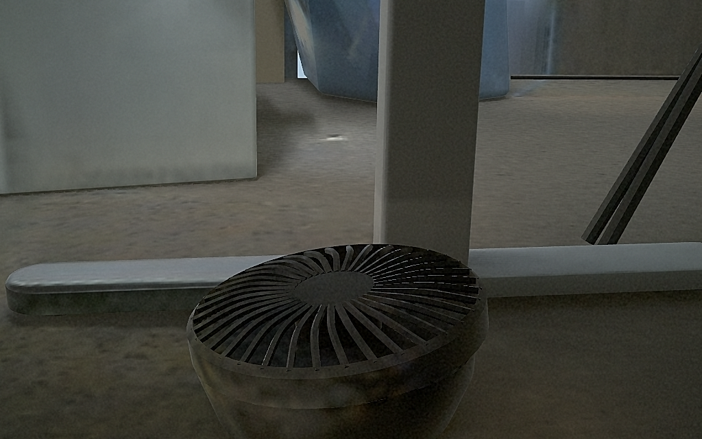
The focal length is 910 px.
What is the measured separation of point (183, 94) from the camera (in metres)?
1.129

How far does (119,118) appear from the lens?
43.89 inches

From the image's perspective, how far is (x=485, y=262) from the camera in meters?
0.825

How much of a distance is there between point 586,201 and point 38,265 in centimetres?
66.3

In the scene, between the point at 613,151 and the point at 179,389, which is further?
the point at 613,151

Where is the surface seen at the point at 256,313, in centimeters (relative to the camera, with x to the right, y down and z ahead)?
(-6.3, 6.2, 60.0)

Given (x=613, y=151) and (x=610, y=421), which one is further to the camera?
(x=613, y=151)

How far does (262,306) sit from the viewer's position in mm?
612

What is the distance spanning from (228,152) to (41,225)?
263 millimetres

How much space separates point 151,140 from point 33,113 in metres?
0.141

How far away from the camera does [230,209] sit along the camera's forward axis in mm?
1074

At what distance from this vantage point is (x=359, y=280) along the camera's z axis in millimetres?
632

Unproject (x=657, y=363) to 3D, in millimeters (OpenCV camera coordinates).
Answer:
(242, 114, 720)

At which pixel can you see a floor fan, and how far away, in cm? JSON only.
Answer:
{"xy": [306, 309], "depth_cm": 59.8}

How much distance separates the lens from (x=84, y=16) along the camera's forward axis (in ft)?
3.500

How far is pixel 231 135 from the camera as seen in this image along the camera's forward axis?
116.4 cm

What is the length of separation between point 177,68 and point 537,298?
0.541m

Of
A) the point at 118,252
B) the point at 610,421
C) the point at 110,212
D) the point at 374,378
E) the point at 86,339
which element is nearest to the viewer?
the point at 374,378
